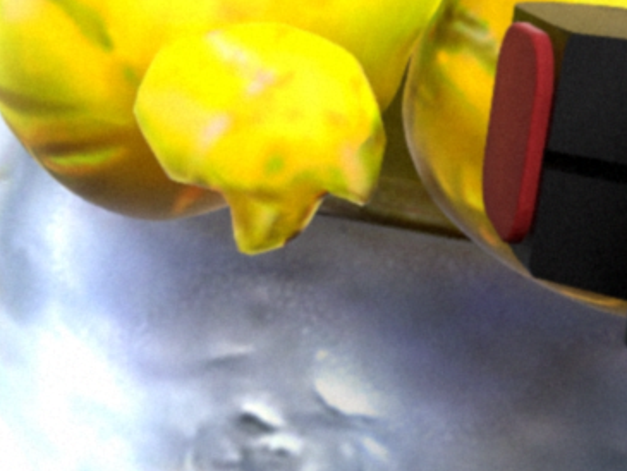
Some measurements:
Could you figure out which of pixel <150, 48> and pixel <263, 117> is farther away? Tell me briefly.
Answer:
I think pixel <150, 48>.
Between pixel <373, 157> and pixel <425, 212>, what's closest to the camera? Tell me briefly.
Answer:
Pixel <373, 157> is in front.
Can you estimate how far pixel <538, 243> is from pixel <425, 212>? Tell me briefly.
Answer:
About 15.2 centimeters.
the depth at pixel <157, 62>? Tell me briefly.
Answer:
Its depth is about 16.1 centimeters.
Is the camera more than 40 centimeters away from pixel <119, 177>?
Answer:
No
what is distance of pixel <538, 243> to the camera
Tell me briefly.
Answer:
That's 14.2 centimeters.
